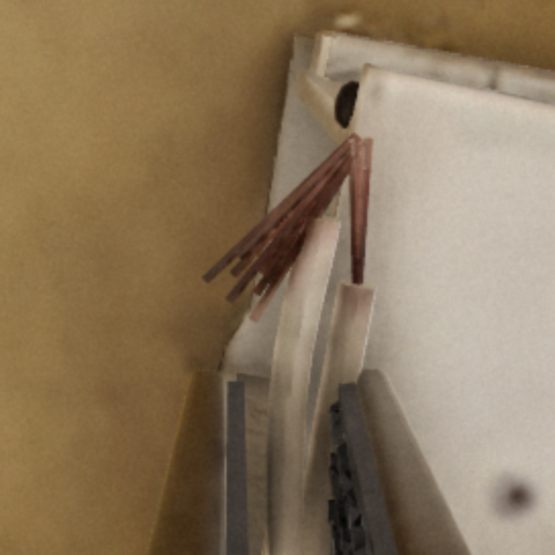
The surface at (x=303, y=131) — depth (centimetres)? 26.8 cm
Is it the case that the surface at (x=194, y=445) is closer to the camera than the surface at (x=468, y=417)? Answer yes or no. yes
the depth at the surface at (x=347, y=407) (centimetres)? 14.4 cm
Can you tell how far the surface at (x=211, y=274) is from the camera (centimetres)? 14.8 cm
So is the surface at (x=343, y=249) further from the camera than 7 cm, would you say? Answer yes or no. yes
